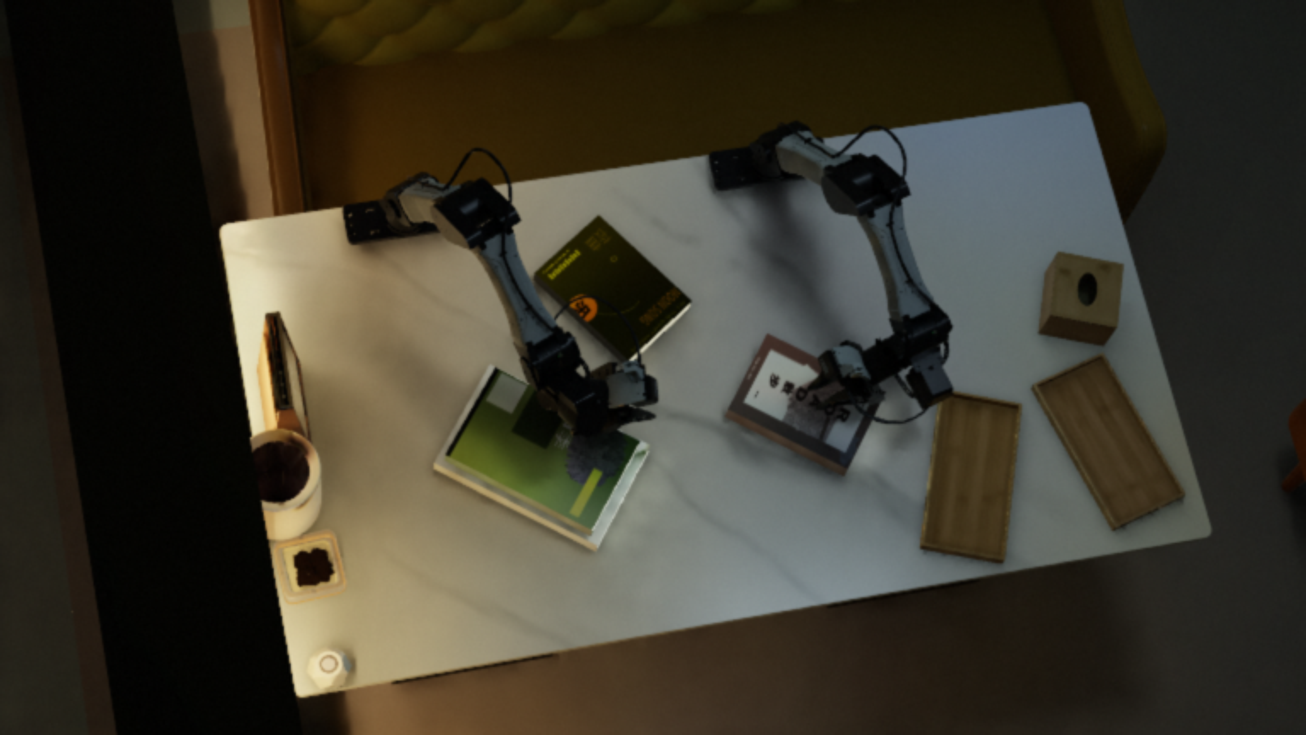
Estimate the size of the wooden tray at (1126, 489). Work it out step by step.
True size ~ 27.5 cm
Opposite edges: (1067, 369), (1149, 513)
Apparent size = sqrt((1149 - 1067)**2 + (513 - 369)**2) = 166 px
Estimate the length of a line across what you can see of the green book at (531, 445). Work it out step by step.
True size ~ 26.1 cm
Opposite edges: (469, 413), (615, 488)
Apparent size = sqrt((615 - 469)**2 + (488 - 413)**2) = 164 px
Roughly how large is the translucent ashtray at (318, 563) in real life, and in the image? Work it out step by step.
True size ~ 9.9 cm
Opposite edges: (278, 574), (341, 558)
Apparent size = sqrt((341 - 278)**2 + (574 - 558)**2) = 65 px
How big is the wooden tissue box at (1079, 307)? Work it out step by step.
True size ~ 14.0 cm
Opposite edges: (1073, 339), (1089, 257)
Apparent size = sqrt((1089 - 1073)**2 + (339 - 257)**2) = 84 px
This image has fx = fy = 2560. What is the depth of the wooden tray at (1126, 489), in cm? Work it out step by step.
Distance from the camera = focal length * true size / apparent size = 2560 * 27.5 / 166 = 424.1 cm
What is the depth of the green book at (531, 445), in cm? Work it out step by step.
Distance from the camera = focal length * true size / apparent size = 2560 * 26.1 / 164 = 407.4 cm
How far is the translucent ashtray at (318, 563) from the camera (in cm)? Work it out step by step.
Distance from the camera = focal length * true size / apparent size = 2560 * 9.9 / 65 = 389.9 cm
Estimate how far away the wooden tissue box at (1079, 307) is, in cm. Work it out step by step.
Distance from the camera = focal length * true size / apparent size = 2560 * 14.0 / 84 = 426.7 cm
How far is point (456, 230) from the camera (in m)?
3.79
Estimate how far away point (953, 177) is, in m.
4.37
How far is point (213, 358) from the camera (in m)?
3.66
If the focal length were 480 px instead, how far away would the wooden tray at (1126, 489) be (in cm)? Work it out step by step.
Distance from the camera = focal length * true size / apparent size = 480 * 27.5 / 166 = 79.5 cm
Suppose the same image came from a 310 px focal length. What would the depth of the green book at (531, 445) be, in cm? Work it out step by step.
Distance from the camera = focal length * true size / apparent size = 310 * 26.1 / 164 = 49.3 cm
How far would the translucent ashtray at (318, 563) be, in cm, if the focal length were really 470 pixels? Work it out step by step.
Distance from the camera = focal length * true size / apparent size = 470 * 9.9 / 65 = 71.6 cm
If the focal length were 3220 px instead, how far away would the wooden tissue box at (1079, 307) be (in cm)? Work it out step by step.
Distance from the camera = focal length * true size / apparent size = 3220 * 14.0 / 84 = 536.7 cm
